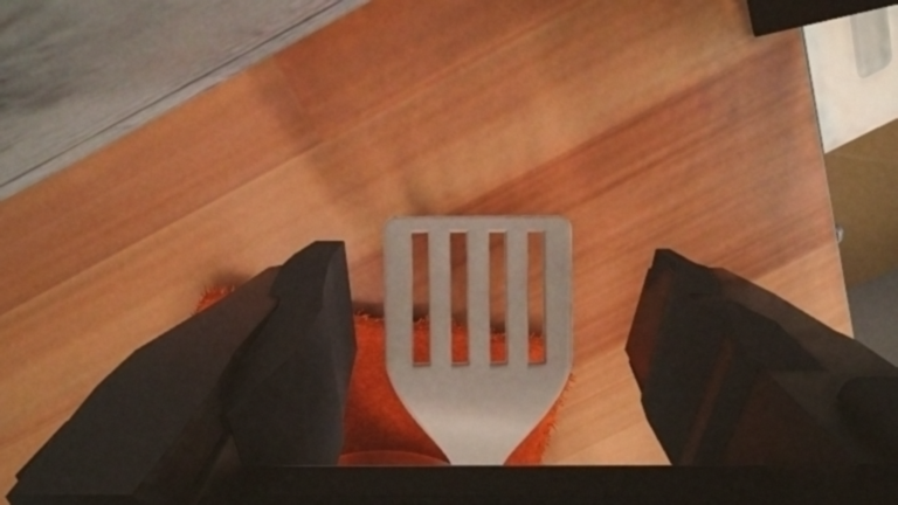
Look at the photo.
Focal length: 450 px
Up or down, in the image from the gripper's camera, to point the fingers at the surface at [657, 135]?
Up
Determine whether the surface at [614, 344] or the surface at [427, 116] is closer to the gripper's fingertip.
The surface at [427, 116]
how far forward along the gripper's pointing direction is the surface at [657, 135] relative to the finger tips
1.7 inches
The surface at [657, 135] - right of the hand or not?
Yes
